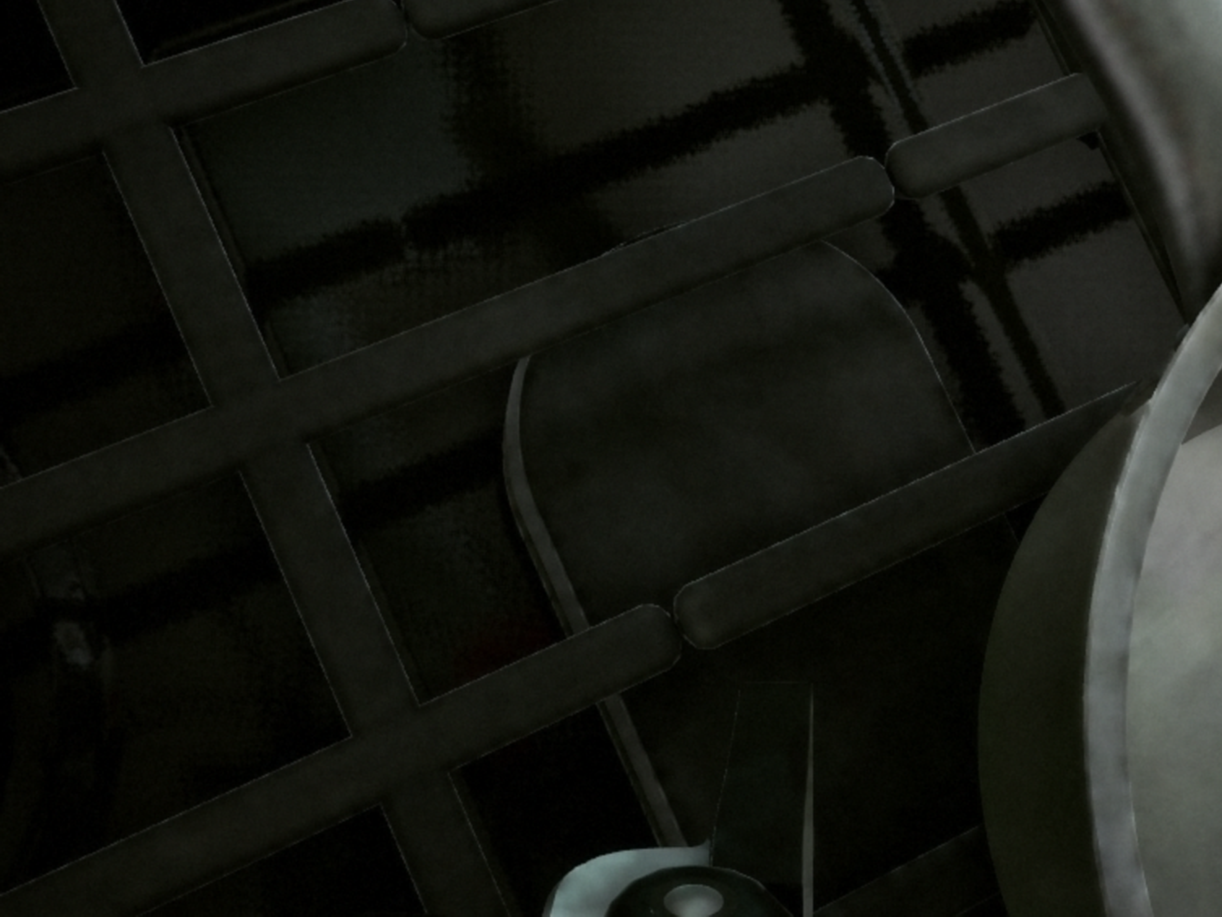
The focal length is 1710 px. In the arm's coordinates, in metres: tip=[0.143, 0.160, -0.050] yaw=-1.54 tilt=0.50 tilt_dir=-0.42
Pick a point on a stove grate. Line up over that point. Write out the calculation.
Stove grate: at (228, 349)
Spot straight below the gripper: (1107, 758)
Offset right in the image ≈ -0.098 m
Offset up in the image ≈ 0.057 m
Image right, in the arm's axes = (cos(yaw), sin(yaw)) = (cos(-1.54), sin(-1.54)) = (0.031, -1.000)
Image up, in the arm's axes = (-sin(yaw), cos(yaw)) = (1.000, 0.031)
Move = offset right × image right + offset up × image up = -0.098 × (0.031, -1.000) + 0.057 × (1.000, 0.031) = (0.054, 0.100) m
Goal = tip + move = (0.143, 0.160) + (0.054, 0.100) = (0.197, 0.260) m
Length of the move = √(0.054² + 0.100²) = 0.114 m
Lined up before moving (within 0.02 m)? 0.114 ≥ 0.02, so no
